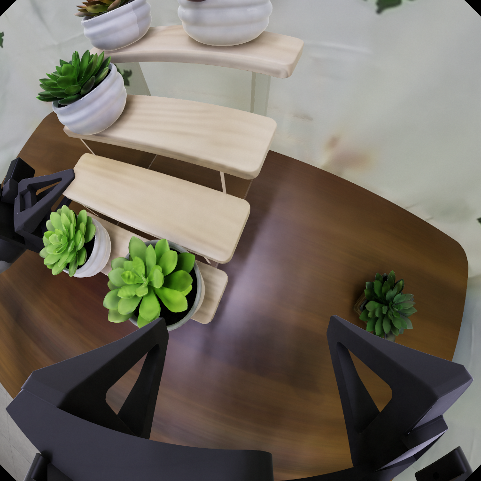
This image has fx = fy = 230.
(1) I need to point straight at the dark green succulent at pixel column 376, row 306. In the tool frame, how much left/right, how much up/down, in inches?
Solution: The gripper should go 5.5 inches to the right and 2.2 inches down.
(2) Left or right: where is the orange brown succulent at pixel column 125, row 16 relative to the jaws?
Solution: Pretty sure it's left.
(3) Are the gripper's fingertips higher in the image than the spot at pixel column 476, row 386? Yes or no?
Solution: Yes.
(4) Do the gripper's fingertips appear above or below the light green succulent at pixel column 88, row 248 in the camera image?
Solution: The gripper's fingertips appear below the light green succulent at pixel column 88, row 248 in the camera image.
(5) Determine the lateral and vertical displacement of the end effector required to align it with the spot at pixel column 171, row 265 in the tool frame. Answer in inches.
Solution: In the end effector's frame, pointing the fingers straight at the spot at pixel column 171, row 265 calls for a shift of 1.9 inches to the left and 0.7 inches up.
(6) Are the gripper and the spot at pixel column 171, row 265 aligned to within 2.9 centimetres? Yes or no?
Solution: no
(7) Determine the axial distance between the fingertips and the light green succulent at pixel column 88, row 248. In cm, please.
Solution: 7.6 centimetres forward.
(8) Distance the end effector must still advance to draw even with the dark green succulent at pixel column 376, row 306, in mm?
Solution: Roughly 79 millimetres ahead of the tips.
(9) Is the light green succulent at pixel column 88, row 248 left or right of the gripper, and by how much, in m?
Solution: 0.148 metres to the left or so.
